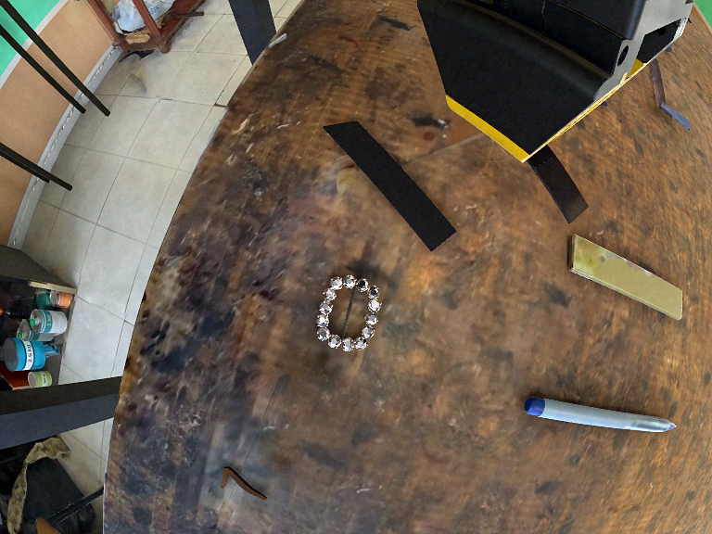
### What's the depth of the pale yellow-green strip located at <633, 279> in this frame in centimetres? Just the number.
13.7

### Work out how far the black strip located at <560, 182> is from the camera's viewpoint. I need it in centimetres. Just the number.
11.5

### depth of the blue can located at <27, 359>
I need it in centimetres. Just the number.
79.4

### How far back from the lens is the silver rhinestone buckle located at <363, 283> in centimetres? Just the number.
13.7

### Tell me how far into the scene the bent brown strip located at <223, 484> sits, measured from the camera. I need it in centimetres. Just the number.
12.2

### What distance is there between the spot at <433, 275> and the blue can located at <27, 359> in centimetres? Just the number.
154.1

